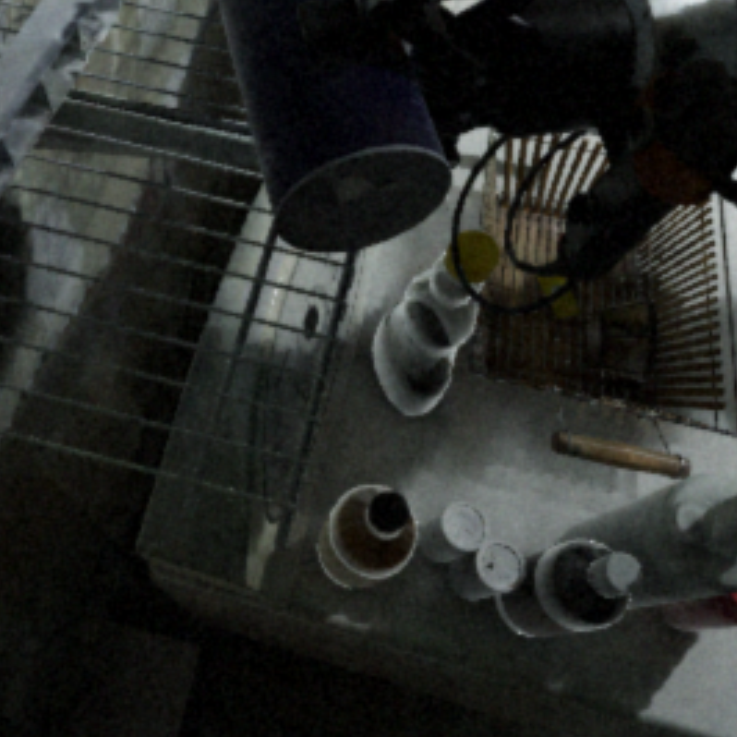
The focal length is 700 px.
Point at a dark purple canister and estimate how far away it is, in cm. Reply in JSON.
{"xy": [356, 175], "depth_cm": 30.3}
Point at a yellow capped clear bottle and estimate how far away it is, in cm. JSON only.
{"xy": [425, 358], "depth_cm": 62.4}
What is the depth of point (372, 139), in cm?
29.1
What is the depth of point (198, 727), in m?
1.381
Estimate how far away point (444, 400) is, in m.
0.731
